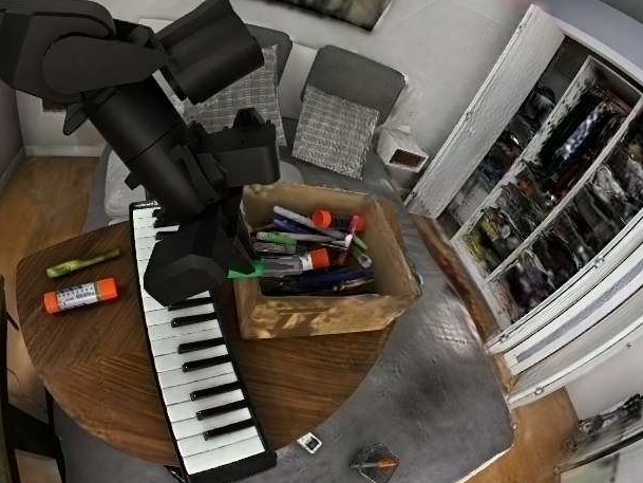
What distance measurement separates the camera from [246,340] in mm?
391

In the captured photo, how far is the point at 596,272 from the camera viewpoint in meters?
1.253

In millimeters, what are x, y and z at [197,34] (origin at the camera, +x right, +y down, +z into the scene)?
(-79, -138, 167)

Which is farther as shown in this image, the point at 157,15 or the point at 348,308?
the point at 157,15

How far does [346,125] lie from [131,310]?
153.7cm

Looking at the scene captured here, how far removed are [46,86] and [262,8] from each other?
6.008 feet

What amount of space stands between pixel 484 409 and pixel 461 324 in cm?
39.9

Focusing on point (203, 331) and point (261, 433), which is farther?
point (203, 331)

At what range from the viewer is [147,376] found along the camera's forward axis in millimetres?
307

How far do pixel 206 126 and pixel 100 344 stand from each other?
118.6cm

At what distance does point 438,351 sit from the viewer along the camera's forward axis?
1139 mm

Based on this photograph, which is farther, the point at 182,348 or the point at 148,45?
the point at 182,348

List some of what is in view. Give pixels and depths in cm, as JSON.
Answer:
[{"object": "glue stick", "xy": [324, 218], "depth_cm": 48.2}, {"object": "black pen holder", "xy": [365, 470], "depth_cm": 74.6}, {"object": "checkered pillow", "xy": [338, 140], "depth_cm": 162.5}]

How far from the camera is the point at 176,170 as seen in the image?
205 mm

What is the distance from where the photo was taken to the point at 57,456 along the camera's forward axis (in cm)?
53.7

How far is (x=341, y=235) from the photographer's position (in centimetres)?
52.9

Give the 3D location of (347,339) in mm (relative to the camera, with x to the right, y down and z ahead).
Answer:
(40, 145, 451)

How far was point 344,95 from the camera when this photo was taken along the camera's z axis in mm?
1802
